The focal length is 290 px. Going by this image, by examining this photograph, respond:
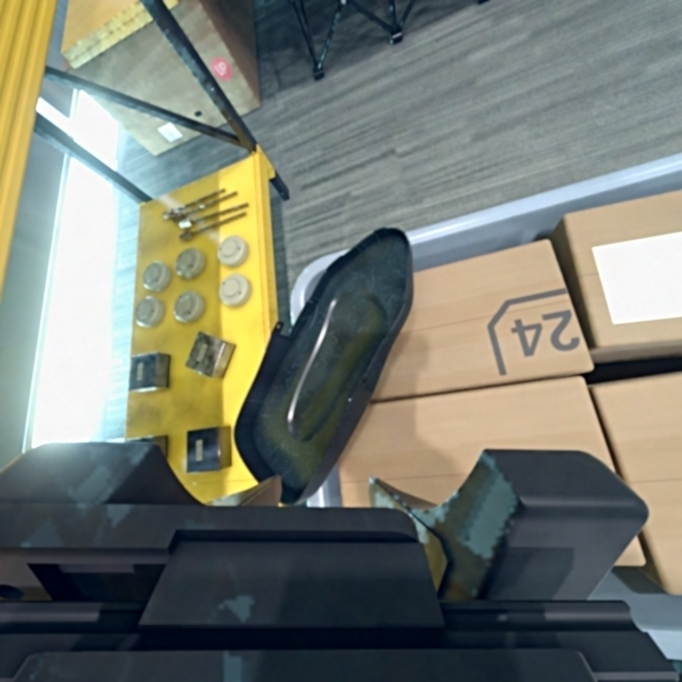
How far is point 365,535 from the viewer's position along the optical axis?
0.113 ft

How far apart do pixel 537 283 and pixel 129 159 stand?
6.407ft

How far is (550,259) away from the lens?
11.87 inches

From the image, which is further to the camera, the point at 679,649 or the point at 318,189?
the point at 318,189

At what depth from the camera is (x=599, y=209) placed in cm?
29.6

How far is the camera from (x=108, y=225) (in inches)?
56.02

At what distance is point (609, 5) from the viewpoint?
883 mm

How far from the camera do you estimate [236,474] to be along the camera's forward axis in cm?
70.2

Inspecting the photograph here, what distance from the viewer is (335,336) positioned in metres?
0.356

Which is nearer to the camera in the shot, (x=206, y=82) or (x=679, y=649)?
(x=679, y=649)

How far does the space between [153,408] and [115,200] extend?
1242 mm

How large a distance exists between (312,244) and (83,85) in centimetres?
67.3

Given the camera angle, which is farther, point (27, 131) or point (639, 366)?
point (639, 366)

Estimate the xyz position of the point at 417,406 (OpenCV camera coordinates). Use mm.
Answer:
(81, 69, 305)

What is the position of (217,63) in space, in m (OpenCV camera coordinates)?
(-0.467, -1.052, 1.093)

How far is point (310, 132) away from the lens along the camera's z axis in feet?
3.756

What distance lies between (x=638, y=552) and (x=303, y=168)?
50.35 inches
